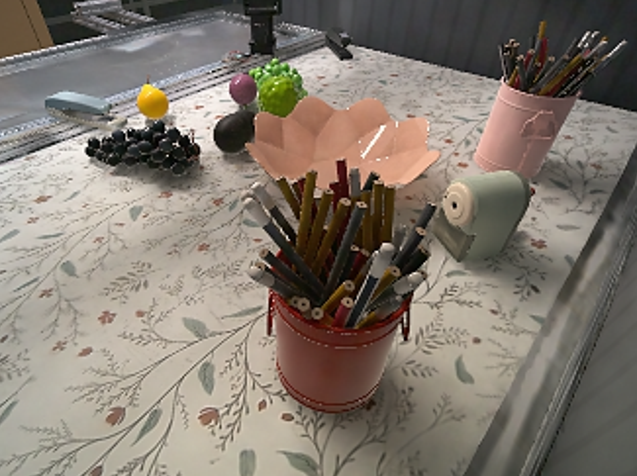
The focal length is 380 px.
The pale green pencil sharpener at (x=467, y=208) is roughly 8.4cm across.
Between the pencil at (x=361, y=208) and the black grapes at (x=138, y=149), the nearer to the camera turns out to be the pencil.
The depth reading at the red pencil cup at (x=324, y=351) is 24.3cm.
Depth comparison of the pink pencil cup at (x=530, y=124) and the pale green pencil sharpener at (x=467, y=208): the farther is the pink pencil cup.
